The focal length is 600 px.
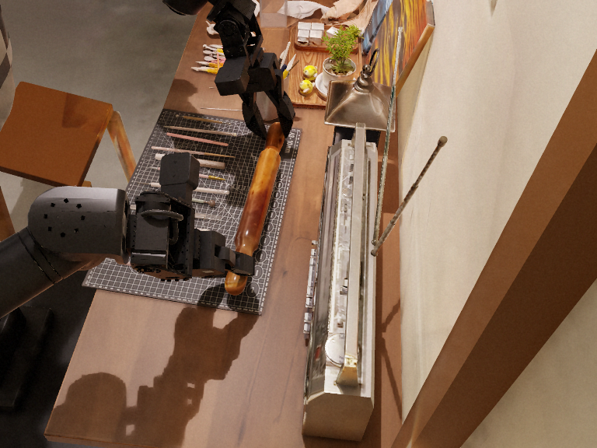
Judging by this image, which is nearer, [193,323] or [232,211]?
[193,323]

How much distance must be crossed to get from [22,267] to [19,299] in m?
0.04

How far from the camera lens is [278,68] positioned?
3.602 ft

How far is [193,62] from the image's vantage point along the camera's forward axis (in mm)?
1374

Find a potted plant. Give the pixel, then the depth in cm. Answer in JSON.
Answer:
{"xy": [334, 69], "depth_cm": 128.6}

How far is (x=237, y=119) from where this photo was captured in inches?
49.38

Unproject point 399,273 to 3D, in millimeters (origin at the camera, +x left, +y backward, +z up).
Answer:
(-174, -1032, -86)

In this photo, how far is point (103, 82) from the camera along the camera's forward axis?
2.47m

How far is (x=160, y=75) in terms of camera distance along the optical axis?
2.52 meters

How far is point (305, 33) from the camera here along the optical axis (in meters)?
1.41

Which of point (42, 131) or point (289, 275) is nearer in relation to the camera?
point (289, 275)

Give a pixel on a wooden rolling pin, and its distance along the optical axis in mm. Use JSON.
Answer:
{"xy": [258, 208], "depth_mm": 1039}

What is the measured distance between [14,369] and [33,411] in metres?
0.11

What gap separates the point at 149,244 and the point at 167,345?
0.27m

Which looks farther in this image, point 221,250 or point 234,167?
point 234,167

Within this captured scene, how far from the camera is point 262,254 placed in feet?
3.40

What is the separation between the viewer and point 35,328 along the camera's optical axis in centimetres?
139.5

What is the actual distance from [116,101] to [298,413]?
1.86m

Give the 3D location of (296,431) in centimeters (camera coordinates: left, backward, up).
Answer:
(0.3, -84.9, -29.5)

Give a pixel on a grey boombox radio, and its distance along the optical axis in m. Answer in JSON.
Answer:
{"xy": [343, 222], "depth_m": 0.905}
